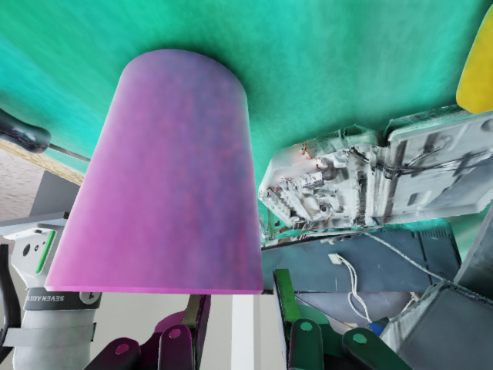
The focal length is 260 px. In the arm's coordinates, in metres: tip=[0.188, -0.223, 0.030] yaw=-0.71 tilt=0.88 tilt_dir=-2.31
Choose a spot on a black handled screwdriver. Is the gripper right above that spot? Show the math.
Black handled screwdriver: at (16, 129)
Where the gripper would land: (243, 129)
Gap right in the picture ≈ -0.176 m
Gap up in the picture ≈ -0.007 m
Picture right, in the arm's axes = (cos(yaw), sin(yaw)) = (cos(-0.71), sin(-0.71)) = (0.758, -0.652)
Picture up, in the arm's axes = (-sin(yaw), cos(yaw)) = (0.652, 0.758)
Move = gap right * picture right + gap up * picture up = -0.176 * (0.758, -0.652) + (-0.007) * (0.652, 0.758) = (-0.138, 0.109) m
Goal = tip + move = (0.188, -0.223) + (-0.138, 0.109) = (0.050, -0.114) m
Distance to move = sqrt((-0.138)^2 + 0.109^2) = 0.176 m
Lined up (within 0.02 m)? 0.176 >= 0.02, so no
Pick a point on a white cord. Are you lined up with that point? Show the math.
White cord: at (337, 260)
Where the gripper would land: (243, 129)
Gap right in the picture ≈ 0.182 m
Gap up in the picture ≈ -0.385 m
Picture right, in the arm's axes = (cos(yaw), sin(yaw)) = (cos(-0.71), sin(-0.71)) = (0.758, -0.652)
Picture up, in the arm's axes = (-sin(yaw), cos(yaw)) = (0.652, 0.758)
Move = gap right * picture right + gap up * picture up = 0.182 * (0.758, -0.652) + (-0.385) * (0.652, 0.758) = (-0.113, -0.410) m
Goal = tip + move = (0.188, -0.223) + (-0.113, -0.410) = (0.075, -0.633) m
Distance to move = sqrt((-0.113)^2 + (-0.410)^2) = 0.425 m
Lined up (within 0.02 m)? 0.425 >= 0.02, so no
